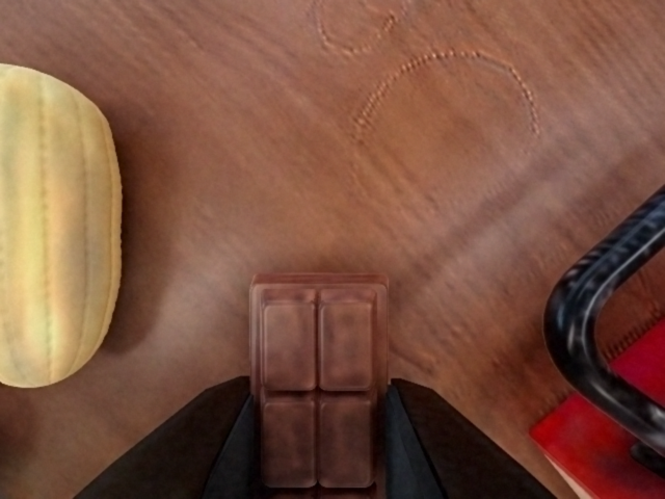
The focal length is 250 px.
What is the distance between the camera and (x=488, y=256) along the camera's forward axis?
0.303 ft

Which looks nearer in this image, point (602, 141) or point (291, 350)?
point (291, 350)

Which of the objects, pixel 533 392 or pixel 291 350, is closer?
pixel 291 350

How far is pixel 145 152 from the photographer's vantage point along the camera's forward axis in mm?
90

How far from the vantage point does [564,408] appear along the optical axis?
0.09 metres

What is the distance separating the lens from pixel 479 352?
0.09m

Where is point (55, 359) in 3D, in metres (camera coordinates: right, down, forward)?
(-0.074, 0.029, 0.066)

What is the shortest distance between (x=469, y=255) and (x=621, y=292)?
0.06 metres

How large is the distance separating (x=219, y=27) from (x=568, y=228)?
149 mm

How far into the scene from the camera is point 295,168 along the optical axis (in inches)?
3.59

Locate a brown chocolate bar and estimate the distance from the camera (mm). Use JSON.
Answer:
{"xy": [341, 454], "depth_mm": 51}

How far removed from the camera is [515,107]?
93 millimetres

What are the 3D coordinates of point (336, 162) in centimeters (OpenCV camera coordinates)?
(0.1, -3.2, 9.1)

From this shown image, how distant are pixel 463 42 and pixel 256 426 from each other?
0.14 meters

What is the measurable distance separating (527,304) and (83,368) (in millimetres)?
163

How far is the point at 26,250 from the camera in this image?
0.06m

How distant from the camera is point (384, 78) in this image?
9.2cm

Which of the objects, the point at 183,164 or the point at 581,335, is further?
the point at 183,164
